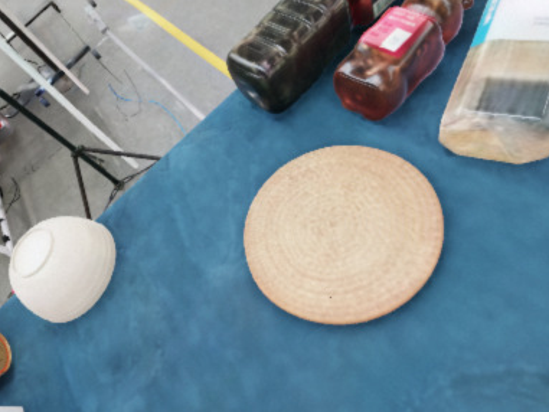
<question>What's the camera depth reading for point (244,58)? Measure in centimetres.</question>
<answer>34.9 cm</answer>
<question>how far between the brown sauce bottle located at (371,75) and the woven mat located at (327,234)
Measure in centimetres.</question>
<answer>13.4 cm</answer>
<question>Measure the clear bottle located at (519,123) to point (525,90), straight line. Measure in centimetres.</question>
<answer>2.3 cm</answer>
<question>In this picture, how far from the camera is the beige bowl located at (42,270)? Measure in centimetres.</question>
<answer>31.2 cm</answer>
